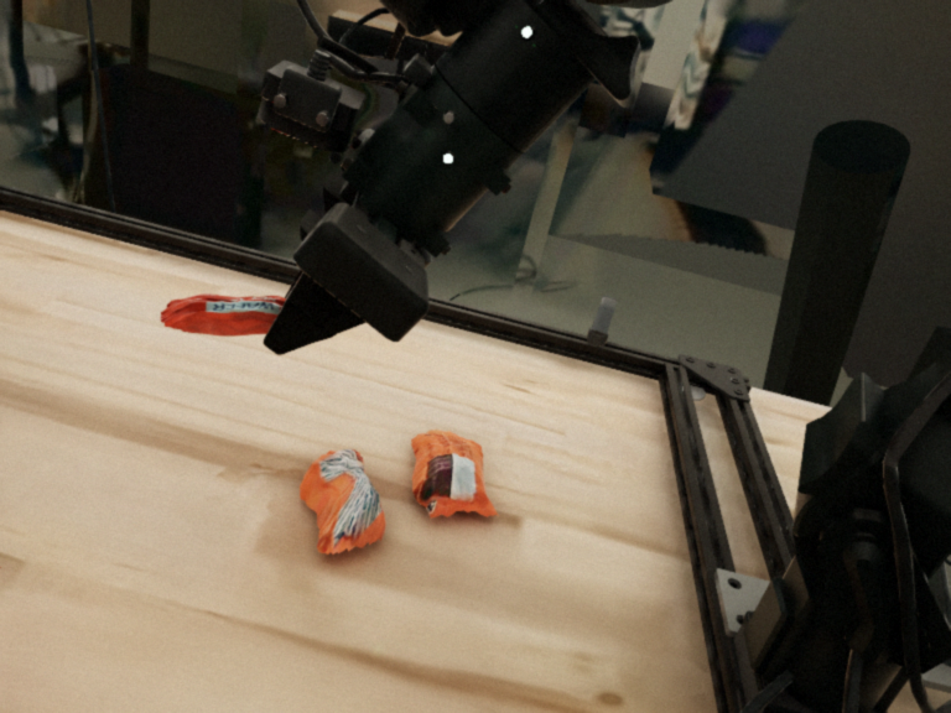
Grasp planning: width of the orange candy at (332, 472), in centimetres?
4.0
what depth is the orange candy at (332, 472) at
[centimetres]
49.2
